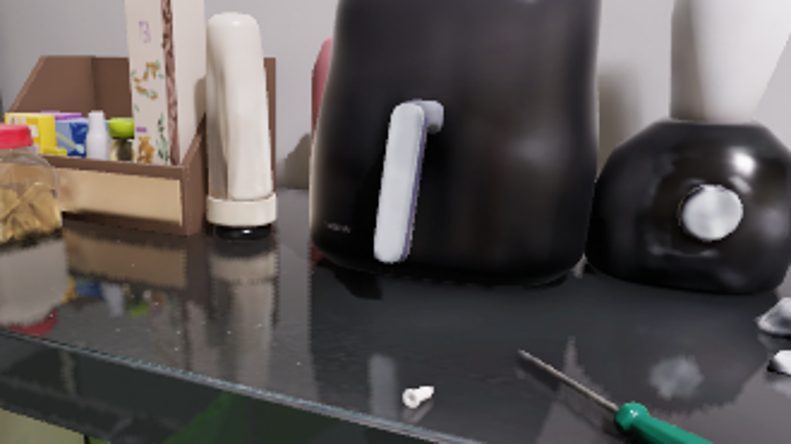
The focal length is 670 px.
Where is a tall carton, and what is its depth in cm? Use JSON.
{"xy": [178, 61], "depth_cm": 72.0}
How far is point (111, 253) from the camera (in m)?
0.698
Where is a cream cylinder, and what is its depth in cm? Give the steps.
Location: (248, 190)
Edge pixels: (240, 14), (240, 239)
Size in the image = 239 − 14 = 225 px
Actual size ≈ 22.7 cm
Distance from the camera = focal length × actual size / size in the image = 670 × 22.7 / 225 = 67.6 cm
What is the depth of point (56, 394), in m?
0.499
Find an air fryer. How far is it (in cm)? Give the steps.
Location: (408, 181)
Edge pixels: (326, 83), (599, 113)
Size in the image = √((599 − 326)² + (113 − 83)²) = 275 px
Actual size ≈ 23.4 cm
Distance from the camera = focal length × actual size / size in the image = 670 × 23.4 / 275 = 57.0 cm
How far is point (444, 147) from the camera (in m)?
0.561
